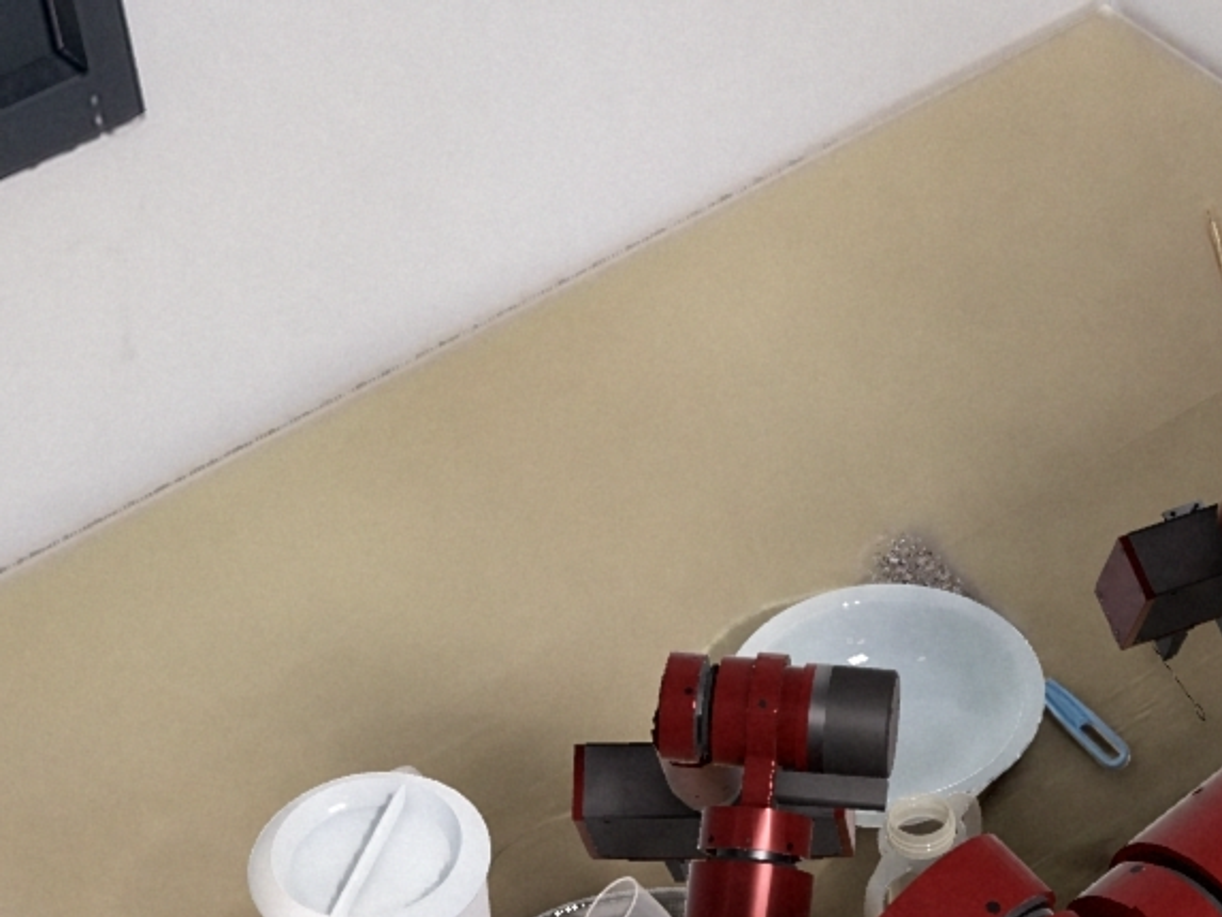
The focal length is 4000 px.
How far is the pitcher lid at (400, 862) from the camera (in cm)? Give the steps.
Real span ≈ 13.4 cm
Endpoints: (250, 862), (489, 862)
Span in the image = 489 - 250 = 239 px
Depth = focal length · real span / span in the image = 4000 · 13.4 / 239 = 224.3 cm
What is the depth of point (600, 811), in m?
2.177
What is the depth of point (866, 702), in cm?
202.1
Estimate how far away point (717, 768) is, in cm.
209.9
